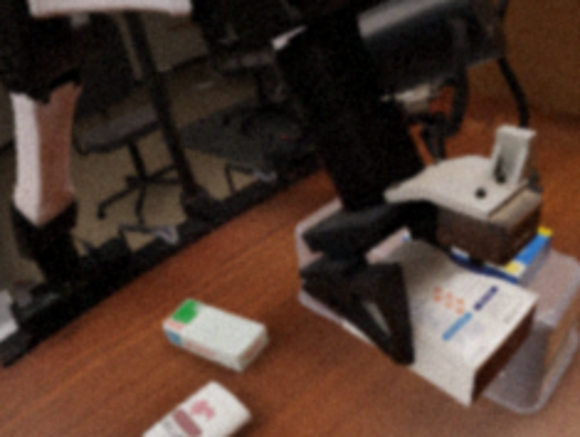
Prompt: I'm trying to tell which is farther from the camera, the white small bottle seen at x=198, y=413 or the spot at pixel x=455, y=174.
Response: The white small bottle seen at x=198, y=413 lies farther out.

Prompt: Tell me if the spot at pixel x=48, y=230 is farther away than the white box seen at x=487, y=324.
Response: Yes.

Prompt: What's the distance to the spot at pixel x=531, y=260 from the camera position? Roughly is fine.
Response: 36cm.

Prompt: How much more distant than the spot at pixel x=509, y=413 is the spot at pixel x=40, y=295? Roughly is fine.
Response: I'd say 25cm.

Prompt: How far away from the viewer does the spot at pixel x=25, y=87 sit? Roughly is fine.
Response: 37cm.

Prompt: Can you tell how far the spot at pixel x=136, y=33 is from the camera? Roughly is fine.
Response: 65cm.

